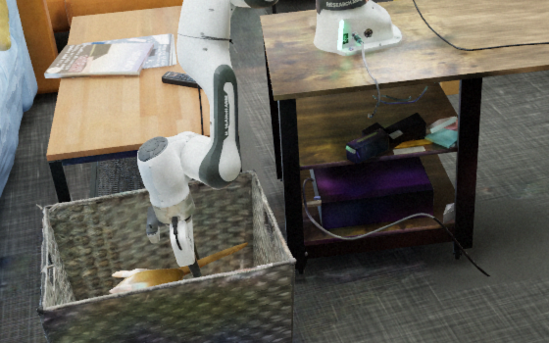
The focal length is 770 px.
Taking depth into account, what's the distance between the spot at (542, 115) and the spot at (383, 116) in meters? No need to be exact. 1.0
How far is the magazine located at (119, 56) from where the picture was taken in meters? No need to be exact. 2.2
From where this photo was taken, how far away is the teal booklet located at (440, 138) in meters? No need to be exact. 1.9
